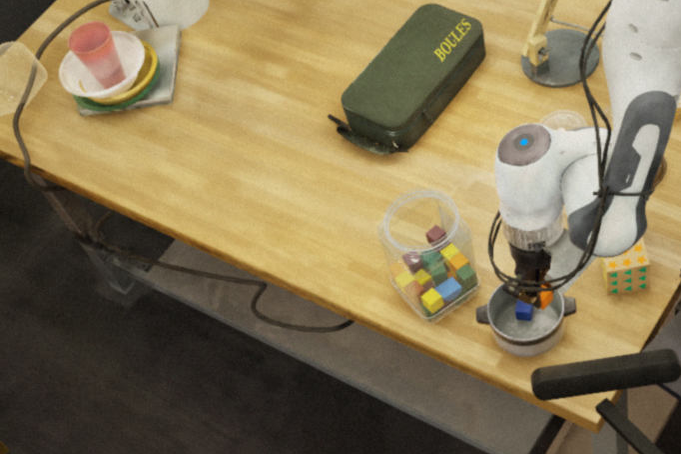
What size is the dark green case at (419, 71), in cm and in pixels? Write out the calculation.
Actual size ≈ 33.6 cm
Edge pixels: (355, 144), (469, 16)
Size in the image = √((469 - 355)² + (144 - 16)²) = 171 px
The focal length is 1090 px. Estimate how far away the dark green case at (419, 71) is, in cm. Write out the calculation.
Distance = focal length × actual size / size in the image = 1090 × 33.6 / 171 = 214.2 cm
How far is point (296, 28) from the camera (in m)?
2.260
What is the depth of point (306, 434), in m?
2.617
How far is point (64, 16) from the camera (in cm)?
239.7
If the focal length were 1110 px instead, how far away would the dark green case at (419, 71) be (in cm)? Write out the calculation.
Distance = focal length × actual size / size in the image = 1110 × 33.6 / 171 = 218.1 cm
